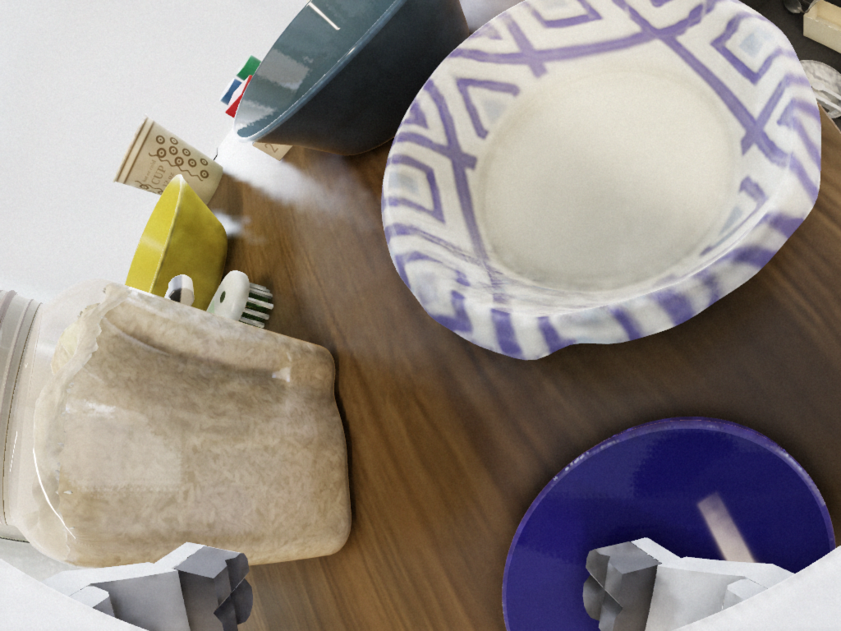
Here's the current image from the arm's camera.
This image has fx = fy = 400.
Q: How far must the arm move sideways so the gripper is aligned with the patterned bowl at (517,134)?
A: 4.3 cm to the right
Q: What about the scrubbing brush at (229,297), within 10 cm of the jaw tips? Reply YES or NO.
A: NO
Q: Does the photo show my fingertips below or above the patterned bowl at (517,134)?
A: below
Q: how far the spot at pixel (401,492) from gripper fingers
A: approx. 7.1 cm
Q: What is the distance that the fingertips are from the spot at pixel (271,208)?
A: approx. 28.7 cm
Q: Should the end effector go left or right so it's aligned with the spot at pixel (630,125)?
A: right
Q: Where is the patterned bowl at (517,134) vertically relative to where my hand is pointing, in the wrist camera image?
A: 15.0 cm up
